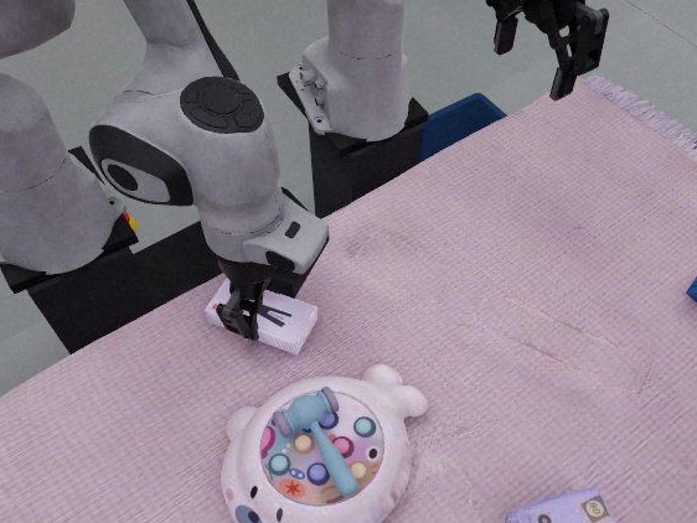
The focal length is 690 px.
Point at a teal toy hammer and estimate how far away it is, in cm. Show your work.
Position in the image: (306, 405)
Edges: (299, 397), (348, 496)
Span in the image = sqrt((348 - 299)**2 + (496 - 397)**2) = 110 px
Physical span ~ 12.1 cm
Distance = focal length * physical span / span in the image = 690 * 12.1 / 110 = 75.9 cm
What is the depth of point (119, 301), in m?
1.027
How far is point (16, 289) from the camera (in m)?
0.911
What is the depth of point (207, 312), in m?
0.877
